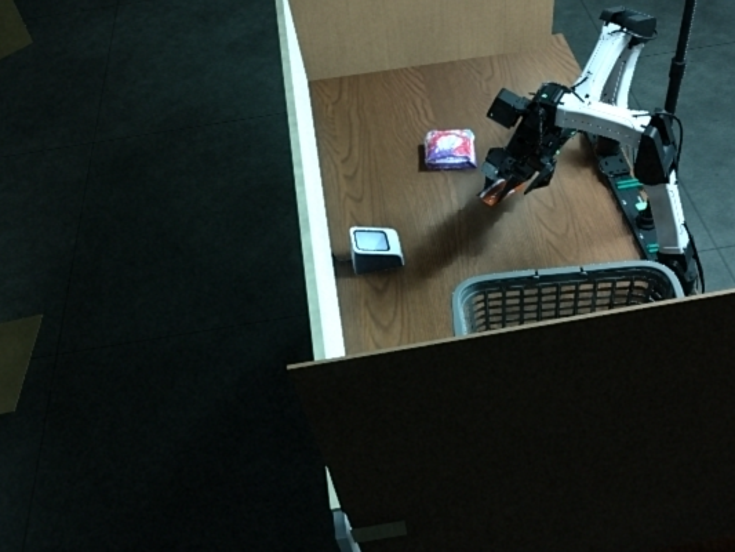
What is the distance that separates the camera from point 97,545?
247.9cm

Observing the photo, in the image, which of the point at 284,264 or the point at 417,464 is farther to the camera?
the point at 284,264

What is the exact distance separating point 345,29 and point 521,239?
90.4 cm

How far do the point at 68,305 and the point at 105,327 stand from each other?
207 millimetres

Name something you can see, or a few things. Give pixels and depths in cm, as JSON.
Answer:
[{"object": "grey plastic basket", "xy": [663, 278], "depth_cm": 161.0}, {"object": "white barcode scanner", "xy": [381, 243], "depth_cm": 203.9}]

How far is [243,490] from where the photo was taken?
2543 mm

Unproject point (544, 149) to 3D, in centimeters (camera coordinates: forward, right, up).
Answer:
(185.0, 39.6, 28.3)

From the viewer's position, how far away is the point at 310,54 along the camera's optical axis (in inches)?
101.31

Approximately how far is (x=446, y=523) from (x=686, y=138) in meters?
2.56

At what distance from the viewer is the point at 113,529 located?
8.229 feet

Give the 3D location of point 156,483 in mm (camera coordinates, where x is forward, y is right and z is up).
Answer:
(2594, -655, -645)

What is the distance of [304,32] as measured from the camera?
251.2cm

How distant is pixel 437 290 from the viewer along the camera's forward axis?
6.604 ft

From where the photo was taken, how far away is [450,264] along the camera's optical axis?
81.28 inches

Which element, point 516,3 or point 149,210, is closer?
point 516,3

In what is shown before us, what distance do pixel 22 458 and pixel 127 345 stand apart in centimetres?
50.5

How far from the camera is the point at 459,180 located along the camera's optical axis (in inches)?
89.13

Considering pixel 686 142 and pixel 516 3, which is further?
pixel 686 142
